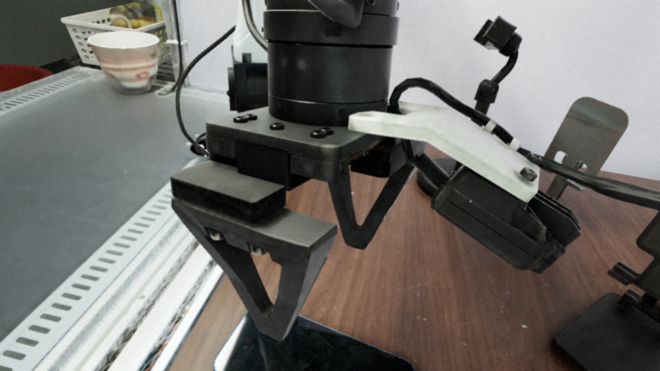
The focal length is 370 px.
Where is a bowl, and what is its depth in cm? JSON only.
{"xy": [138, 55], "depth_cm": 64.2}
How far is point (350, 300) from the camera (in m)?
0.348
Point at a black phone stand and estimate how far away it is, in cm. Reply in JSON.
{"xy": [510, 43], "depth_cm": 41.9}
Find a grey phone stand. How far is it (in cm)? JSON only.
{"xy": [591, 123], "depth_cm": 43.3}
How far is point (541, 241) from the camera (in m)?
0.133
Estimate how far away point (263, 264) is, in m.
0.376
